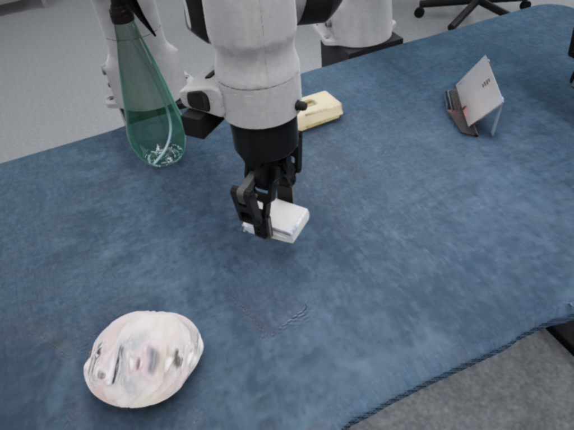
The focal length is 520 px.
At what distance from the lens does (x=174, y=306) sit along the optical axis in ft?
2.196

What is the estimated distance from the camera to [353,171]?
0.841 m

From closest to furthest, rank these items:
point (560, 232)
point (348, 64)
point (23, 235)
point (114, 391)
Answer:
point (114, 391) → point (560, 232) → point (23, 235) → point (348, 64)

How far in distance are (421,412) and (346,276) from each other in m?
0.788

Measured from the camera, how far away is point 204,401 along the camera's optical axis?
1.865ft

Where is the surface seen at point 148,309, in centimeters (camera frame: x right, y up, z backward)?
(-17.7, -12.1, -66.9)

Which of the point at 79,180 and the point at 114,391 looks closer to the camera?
the point at 114,391

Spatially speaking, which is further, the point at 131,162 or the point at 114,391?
the point at 131,162

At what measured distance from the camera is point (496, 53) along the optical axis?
1.091 metres

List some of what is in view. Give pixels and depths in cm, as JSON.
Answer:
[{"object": "stand", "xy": [478, 84], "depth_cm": 90.8}, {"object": "green bottle", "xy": [143, 124], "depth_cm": 82.3}]

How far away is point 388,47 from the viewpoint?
1.184 meters

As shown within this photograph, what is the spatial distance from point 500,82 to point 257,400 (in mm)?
771

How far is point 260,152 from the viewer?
566 mm

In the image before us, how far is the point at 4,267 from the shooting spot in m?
0.749

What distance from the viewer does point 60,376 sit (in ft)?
1.993

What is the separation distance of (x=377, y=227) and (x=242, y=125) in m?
0.289

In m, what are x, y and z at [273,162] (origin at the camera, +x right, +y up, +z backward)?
(-0.016, 0.061, -0.607)

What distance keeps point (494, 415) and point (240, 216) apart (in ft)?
3.281
